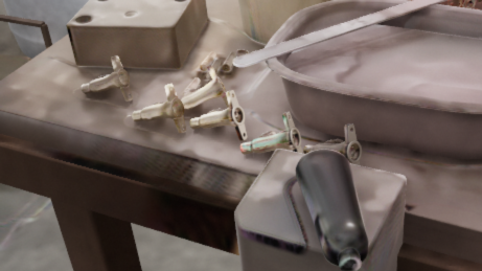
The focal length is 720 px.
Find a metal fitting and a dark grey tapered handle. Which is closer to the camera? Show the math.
Metal fitting: at (274, 140), depth ≈ 47.8 cm
Dark grey tapered handle: at (348, 253), depth ≈ 34.4 cm
Depths: 34.4 < 47.8
Answer: dark grey tapered handle
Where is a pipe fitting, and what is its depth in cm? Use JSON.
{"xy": [188, 103], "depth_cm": 53.8}
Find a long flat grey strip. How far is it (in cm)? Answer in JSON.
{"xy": [305, 41], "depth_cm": 51.2}
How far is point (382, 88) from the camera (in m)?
0.483
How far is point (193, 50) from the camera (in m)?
0.629
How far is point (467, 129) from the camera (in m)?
0.452
